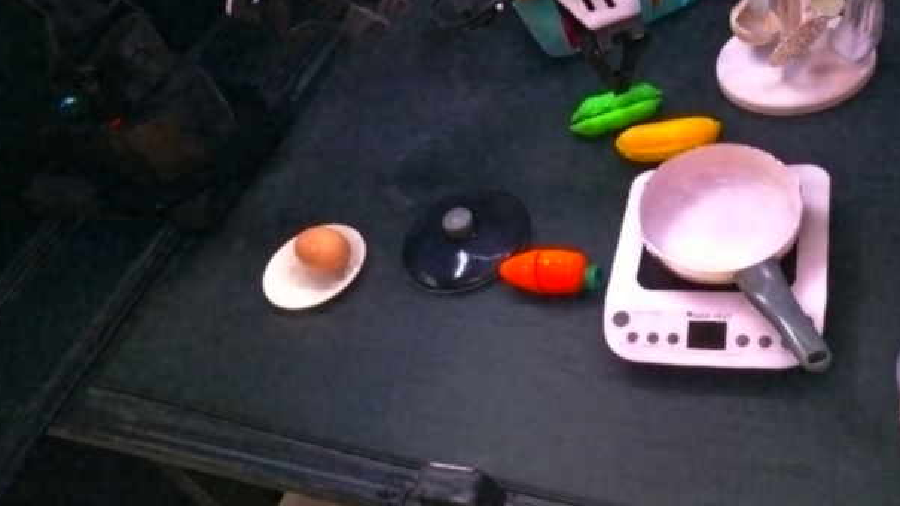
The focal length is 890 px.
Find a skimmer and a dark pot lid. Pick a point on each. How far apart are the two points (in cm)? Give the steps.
Skimmer: at (807, 31), depth ≈ 75.4 cm
Dark pot lid: at (478, 243), depth ≈ 76.5 cm
Gap across the image ≈ 33.2 cm
Depth gap = 76.5 - 75.4 = 1.1 cm
Straight-line distance = √(gap across the image² + depth gap²) = √(33.2² + 1.1²) = 33.2 cm
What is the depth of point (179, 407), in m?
0.76
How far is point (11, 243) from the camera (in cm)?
96.1
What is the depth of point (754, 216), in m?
0.66
